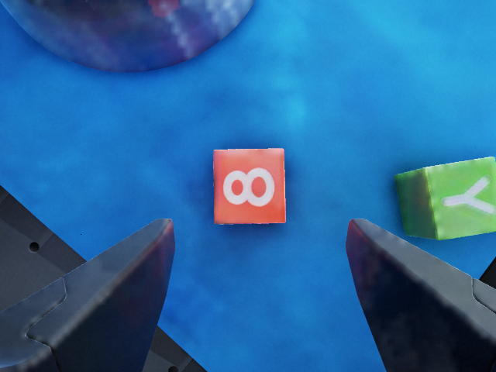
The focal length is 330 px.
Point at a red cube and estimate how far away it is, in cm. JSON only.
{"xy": [258, 188], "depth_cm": 13.3}
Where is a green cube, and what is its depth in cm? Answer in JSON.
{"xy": [457, 211], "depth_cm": 13.3}
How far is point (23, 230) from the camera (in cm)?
16.2
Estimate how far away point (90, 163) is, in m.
0.16
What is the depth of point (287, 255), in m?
0.16
